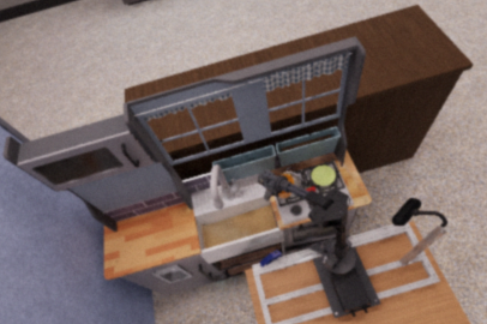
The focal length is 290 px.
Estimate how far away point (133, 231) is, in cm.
122.0
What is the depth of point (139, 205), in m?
1.19
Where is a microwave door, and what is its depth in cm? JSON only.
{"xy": [78, 172], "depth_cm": 88.0}
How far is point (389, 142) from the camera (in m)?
1.58
